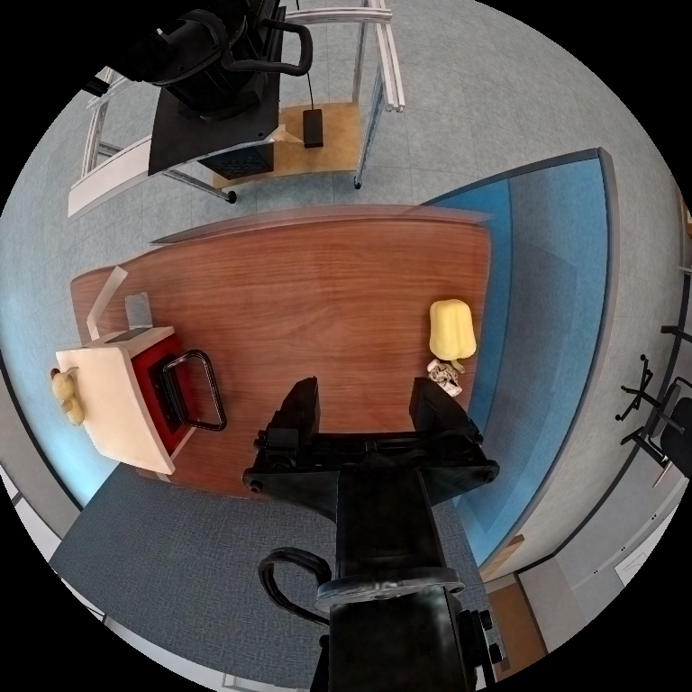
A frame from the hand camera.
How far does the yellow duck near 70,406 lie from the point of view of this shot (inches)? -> 6.2 in
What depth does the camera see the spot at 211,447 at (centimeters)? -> 32.0 cm
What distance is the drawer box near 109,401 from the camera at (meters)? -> 0.177 m
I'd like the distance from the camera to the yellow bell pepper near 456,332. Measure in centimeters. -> 22.5 cm
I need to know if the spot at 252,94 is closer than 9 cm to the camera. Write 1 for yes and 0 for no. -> 0
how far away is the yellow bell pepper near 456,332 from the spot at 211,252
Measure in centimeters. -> 26.2 cm
